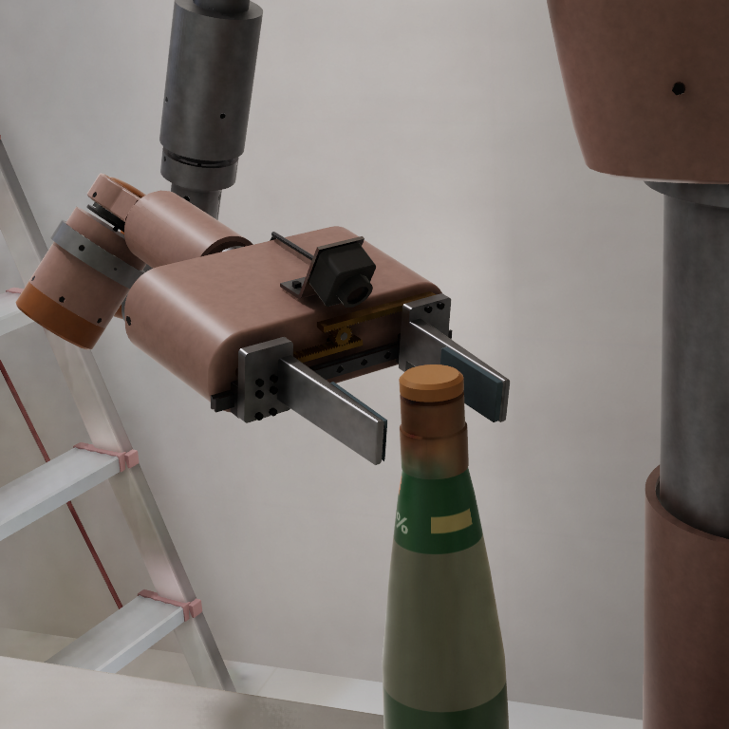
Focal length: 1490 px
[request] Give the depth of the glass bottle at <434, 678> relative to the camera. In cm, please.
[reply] about 71 cm
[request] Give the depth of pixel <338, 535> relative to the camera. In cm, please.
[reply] about 225 cm
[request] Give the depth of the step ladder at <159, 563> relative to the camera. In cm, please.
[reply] about 203 cm
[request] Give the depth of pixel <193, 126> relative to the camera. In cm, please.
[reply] about 112 cm
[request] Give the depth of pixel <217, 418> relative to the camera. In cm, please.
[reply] about 225 cm
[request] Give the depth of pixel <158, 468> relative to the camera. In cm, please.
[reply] about 232 cm
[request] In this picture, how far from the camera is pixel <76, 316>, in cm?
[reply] about 87 cm
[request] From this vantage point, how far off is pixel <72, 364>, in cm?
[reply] about 198 cm
